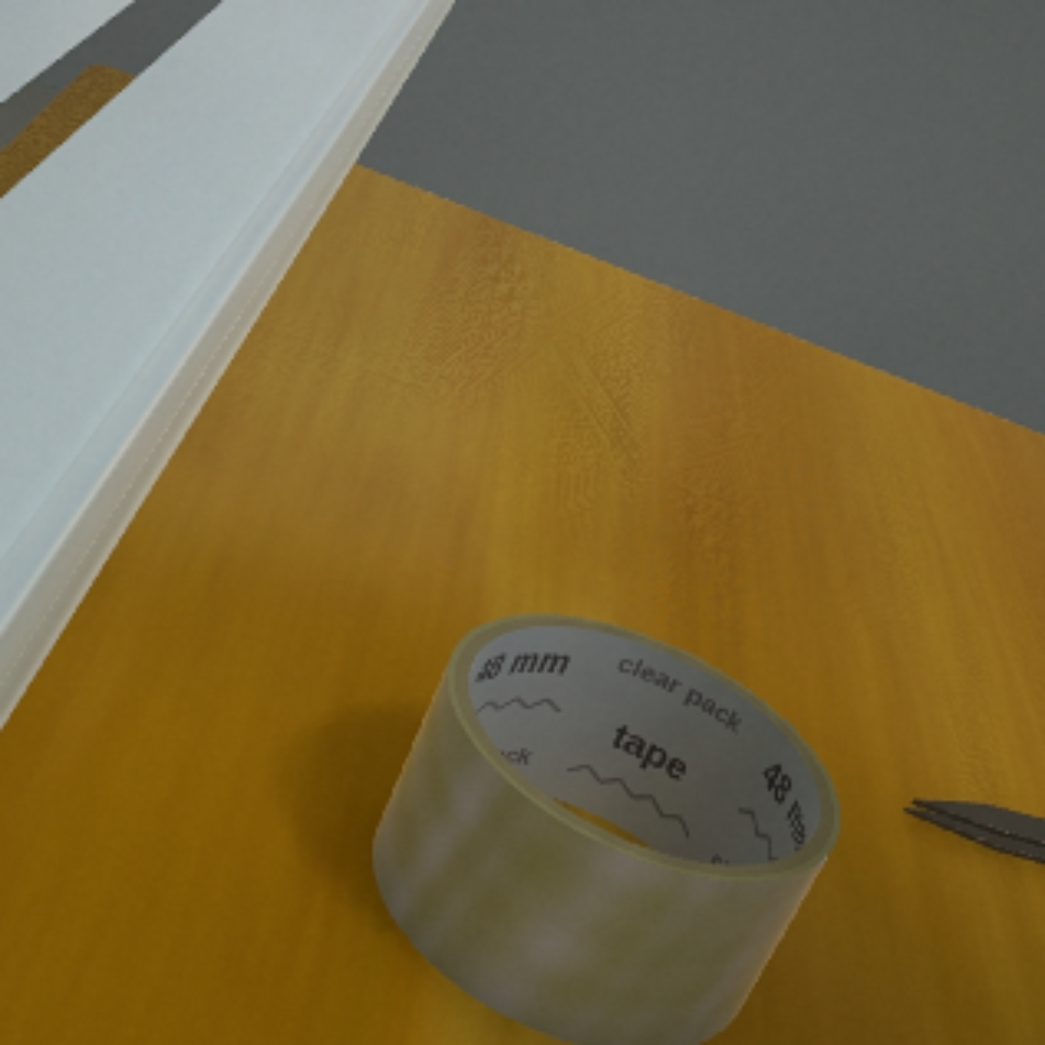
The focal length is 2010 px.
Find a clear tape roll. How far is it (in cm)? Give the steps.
Position in the image: (555, 904)
Opposite edges: (412, 741), (787, 929)
Size in pixels = √((787 - 412)² + (929 - 741)²) = 419 px
True size ≈ 8.2 cm
Depth = focal length × true size / size in pixels = 2010 × 8.2 / 419 = 39.3 cm
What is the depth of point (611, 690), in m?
0.442
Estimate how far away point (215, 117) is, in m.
0.279
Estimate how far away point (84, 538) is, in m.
0.220
